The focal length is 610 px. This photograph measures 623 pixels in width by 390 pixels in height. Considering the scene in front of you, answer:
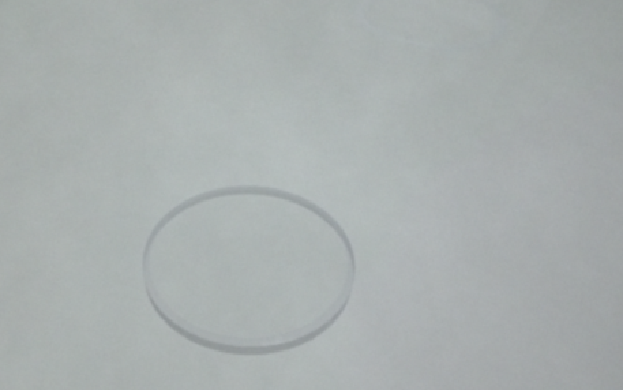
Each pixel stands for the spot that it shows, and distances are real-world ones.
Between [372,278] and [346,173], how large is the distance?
2.1cm

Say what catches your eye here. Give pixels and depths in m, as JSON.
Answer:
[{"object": "clear disc", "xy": [281, 269], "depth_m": 0.079}]

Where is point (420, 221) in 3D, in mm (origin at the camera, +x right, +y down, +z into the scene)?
(15, 4, 91)

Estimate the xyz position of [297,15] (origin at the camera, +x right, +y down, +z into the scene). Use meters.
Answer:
(-0.004, -0.038, 0.134)

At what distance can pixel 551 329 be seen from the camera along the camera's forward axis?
7.9 centimetres

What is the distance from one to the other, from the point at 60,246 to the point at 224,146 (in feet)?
0.104

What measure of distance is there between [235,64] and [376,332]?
6.3 centimetres

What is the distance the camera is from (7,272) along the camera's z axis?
0.077 meters

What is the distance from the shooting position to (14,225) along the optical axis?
8.3 centimetres

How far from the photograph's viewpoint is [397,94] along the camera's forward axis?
114 millimetres

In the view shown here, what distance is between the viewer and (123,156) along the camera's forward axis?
0.096 meters

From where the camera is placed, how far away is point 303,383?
7.0 cm

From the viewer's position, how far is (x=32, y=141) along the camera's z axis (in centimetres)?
9.7

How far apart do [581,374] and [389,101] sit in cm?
5.5

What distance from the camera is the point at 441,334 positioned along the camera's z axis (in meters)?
0.077
